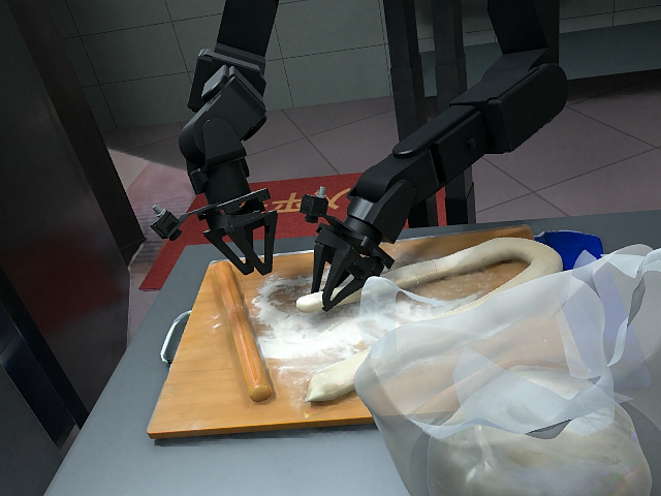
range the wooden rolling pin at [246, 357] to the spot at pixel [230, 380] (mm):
36
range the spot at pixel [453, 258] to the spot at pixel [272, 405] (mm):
318
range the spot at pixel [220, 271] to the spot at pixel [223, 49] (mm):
373
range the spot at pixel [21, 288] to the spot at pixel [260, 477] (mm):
971
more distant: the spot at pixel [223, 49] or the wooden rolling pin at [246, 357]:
spot at pixel [223, 49]
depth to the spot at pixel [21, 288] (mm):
1378
